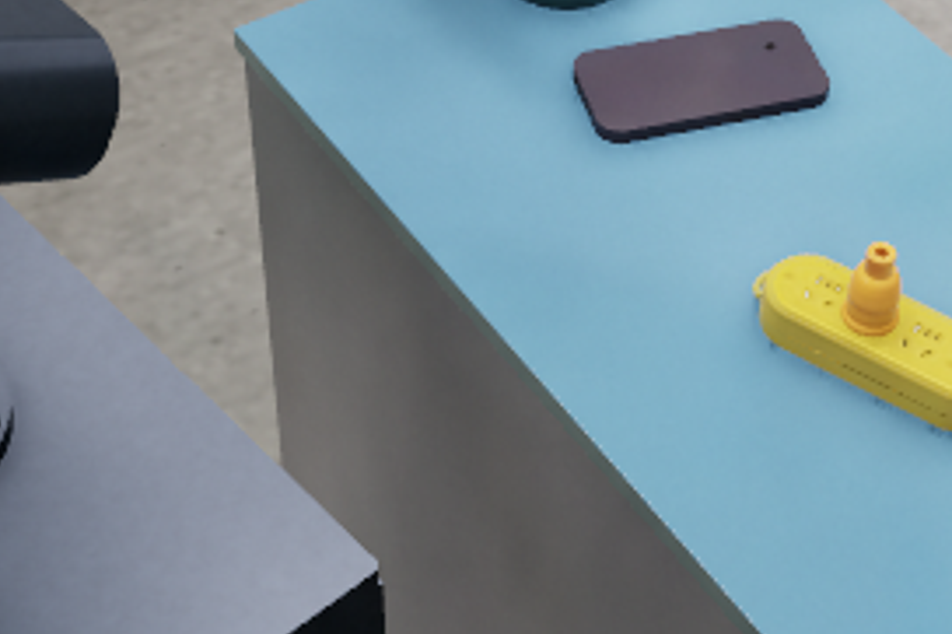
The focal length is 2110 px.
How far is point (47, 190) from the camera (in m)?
2.473
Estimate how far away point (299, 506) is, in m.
0.638
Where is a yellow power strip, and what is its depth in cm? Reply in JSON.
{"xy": [796, 302], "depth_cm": 124.8}
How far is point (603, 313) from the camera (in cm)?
126.8
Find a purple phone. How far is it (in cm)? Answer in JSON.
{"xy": [778, 50], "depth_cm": 144.6}
